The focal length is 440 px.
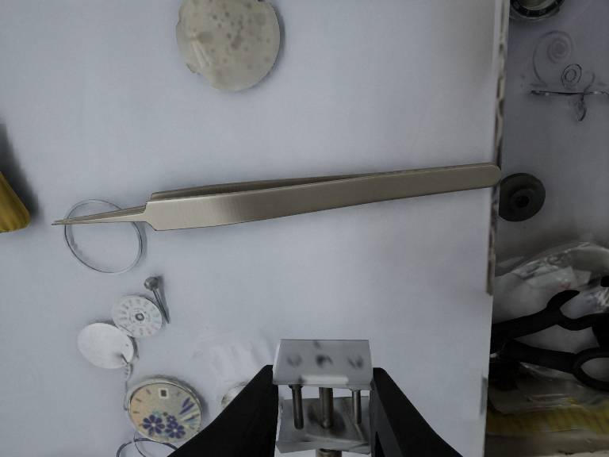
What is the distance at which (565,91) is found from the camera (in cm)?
28.5

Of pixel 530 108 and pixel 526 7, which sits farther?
pixel 530 108

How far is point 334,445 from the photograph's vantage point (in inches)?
4.26

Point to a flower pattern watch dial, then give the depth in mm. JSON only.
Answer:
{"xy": [155, 401], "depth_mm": 168}

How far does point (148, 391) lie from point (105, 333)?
2.9 centimetres

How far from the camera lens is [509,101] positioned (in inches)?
11.37

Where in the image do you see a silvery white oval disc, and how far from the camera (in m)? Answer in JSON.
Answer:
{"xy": [113, 355], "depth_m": 0.162}

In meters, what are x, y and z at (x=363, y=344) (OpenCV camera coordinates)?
(0.015, 0.030, 0.111)

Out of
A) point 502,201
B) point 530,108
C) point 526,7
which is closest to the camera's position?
point 526,7

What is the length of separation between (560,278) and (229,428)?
303 millimetres

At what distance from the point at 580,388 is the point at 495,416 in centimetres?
6.6

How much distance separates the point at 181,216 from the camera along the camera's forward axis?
130mm

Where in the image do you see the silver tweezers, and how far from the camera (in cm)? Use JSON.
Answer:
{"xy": [296, 201], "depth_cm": 12.9}

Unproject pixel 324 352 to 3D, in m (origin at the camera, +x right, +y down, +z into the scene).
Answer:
(0.005, 0.031, 0.109)

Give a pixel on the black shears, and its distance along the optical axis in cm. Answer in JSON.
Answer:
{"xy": [523, 355], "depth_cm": 32.2}

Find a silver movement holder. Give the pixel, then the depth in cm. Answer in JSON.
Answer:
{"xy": [307, 363], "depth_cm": 10.5}

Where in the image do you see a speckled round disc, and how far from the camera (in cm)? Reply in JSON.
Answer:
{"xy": [224, 32], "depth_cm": 11.7}

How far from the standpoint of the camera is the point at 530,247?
12.94 inches

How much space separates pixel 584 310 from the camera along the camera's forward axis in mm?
325

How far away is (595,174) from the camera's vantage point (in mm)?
304

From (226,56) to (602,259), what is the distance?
0.31 metres

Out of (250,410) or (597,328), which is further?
(597,328)

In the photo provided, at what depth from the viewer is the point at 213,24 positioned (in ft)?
0.38
